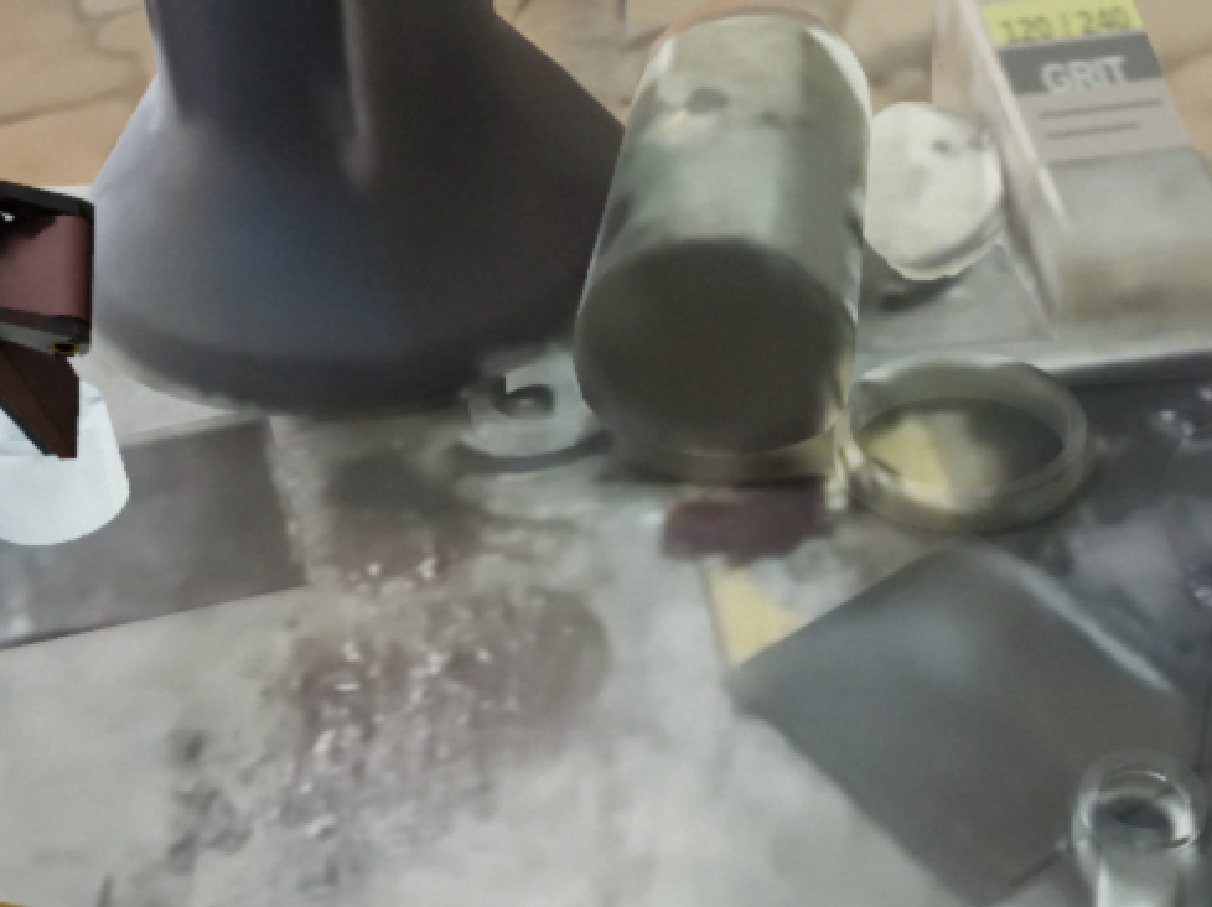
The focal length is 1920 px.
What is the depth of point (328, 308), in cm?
53.5
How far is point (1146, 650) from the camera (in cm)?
44.8
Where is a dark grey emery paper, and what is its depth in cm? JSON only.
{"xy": [955, 734], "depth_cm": 43.0}
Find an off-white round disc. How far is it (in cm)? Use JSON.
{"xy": [930, 179], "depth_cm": 59.0}
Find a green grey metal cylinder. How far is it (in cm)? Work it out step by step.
Position in the image: (685, 340)
Edges: (602, 217), (862, 237)
Size in pixels = sqrt((862 - 602)^2 + (237 - 217)^2) = 261 px
Actual size ≈ 6.9 cm
Distance = focal length * actual size / size in pixels = 1920 * 6.9 / 261 = 50.8 cm
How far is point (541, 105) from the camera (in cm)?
56.4
